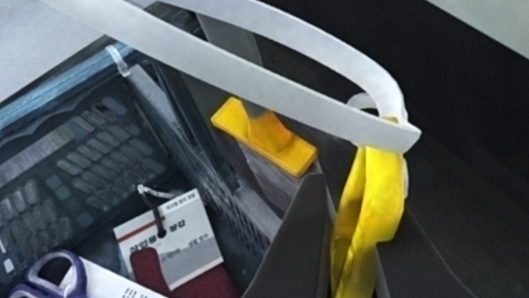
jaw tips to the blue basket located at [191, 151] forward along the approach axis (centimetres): 27
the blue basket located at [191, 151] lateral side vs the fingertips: left
